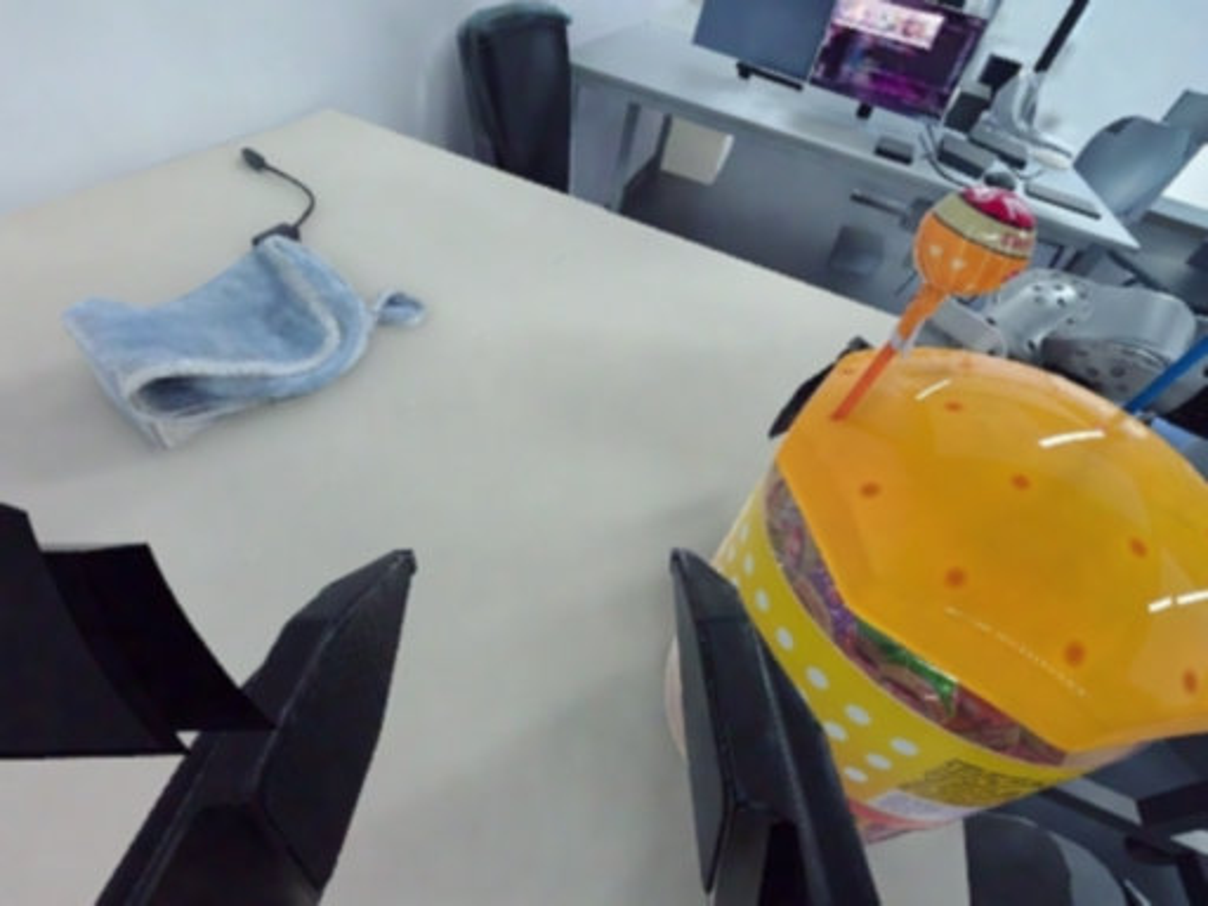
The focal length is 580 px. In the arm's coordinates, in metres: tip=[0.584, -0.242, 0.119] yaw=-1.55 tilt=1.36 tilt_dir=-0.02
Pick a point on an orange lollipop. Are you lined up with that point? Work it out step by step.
Orange lollipop: at (956, 246)
Spot straight below the gripper: (486, 816)
Error right in the picture ≈ 0.086 m
Error up in the picture ≈ 0.065 m
Picture right, in the arm's axes = (cos(yaw), sin(yaw)) = (cos(-1.55), sin(-1.55)) = (0.021, -1.000)
Picture up, in the arm's axes = (-sin(yaw), cos(yaw)) = (1.000, 0.021)
Move = error right · picture right + error up · picture up = 0.086 · (0.021, -1.000) + 0.065 · (1.000, 0.021) = (0.067, -0.085) m
Goal = tip + move = (0.584, -0.242) + (0.067, -0.085) = (0.651, -0.327) m
Distance to move = √(0.067² + (-0.085)²) = 0.108 m
Lined up (within 0.02 m)? 0.108 ≥ 0.02, so no
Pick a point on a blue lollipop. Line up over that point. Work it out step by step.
Blue lollipop: at (1131, 409)
Spot straight below the gripper: (486, 816)
Error right in the picture ≈ 0.186 m
Error up in the picture ≈ 0.077 m
Picture right, in the arm's axes = (cos(yaw), sin(yaw)) = (cos(-1.55), sin(-1.55)) = (0.021, -1.000)
Picture up, in the arm's axes = (-sin(yaw), cos(yaw)) = (1.000, 0.021)
Move = error right · picture right + error up · picture up = 0.186 · (0.021, -1.000) + 0.077 · (1.000, 0.021) = (0.081, -0.184) m
Goal = tip + move = (0.584, -0.242) + (0.081, -0.184) = (0.665, -0.426) m
Distance to move = √(0.081² + (-0.184)²) = 0.201 m
Already lined up (within 0.02 m)? 0.201 ≥ 0.02, so no
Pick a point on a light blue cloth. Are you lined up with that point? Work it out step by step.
Light blue cloth: at (291, 324)
Spot straight below the gripper: (486, 816)
Error right in the picture ≈ -0.193 m
Error up in the picture ≈ 0.310 m
Picture right, in the arm's axes = (cos(yaw), sin(yaw)) = (cos(-1.55), sin(-1.55)) = (0.021, -1.000)
Picture up, in the arm's axes = (-sin(yaw), cos(yaw)) = (1.000, 0.021)
Move = error right · picture right + error up · picture up = -0.193 · (0.021, -1.000) + 0.310 · (1.000, 0.021) = (0.306, 0.200) m
Goal = tip + move = (0.584, -0.242) + (0.306, 0.200) = (0.890, -0.042) m
Distance to move = √(0.306² + 0.200²) = 0.366 m
Lined up (within 0.02 m)? 0.366 ≥ 0.02, so no
